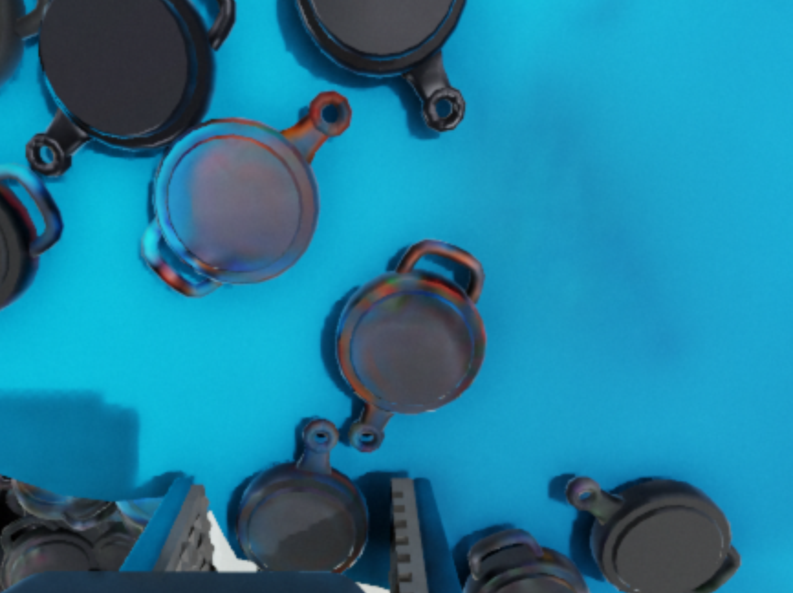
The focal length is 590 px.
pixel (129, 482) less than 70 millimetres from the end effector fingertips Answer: Yep.
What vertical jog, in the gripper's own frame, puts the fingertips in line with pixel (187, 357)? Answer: Up 34 millimetres.
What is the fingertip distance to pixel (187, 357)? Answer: ~40 millimetres.
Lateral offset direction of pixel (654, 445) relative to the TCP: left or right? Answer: Right.
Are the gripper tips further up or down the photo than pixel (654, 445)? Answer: Down.
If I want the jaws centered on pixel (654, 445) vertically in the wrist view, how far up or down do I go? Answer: Up 15 millimetres.
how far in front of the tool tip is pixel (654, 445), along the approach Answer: ~7 millimetres.
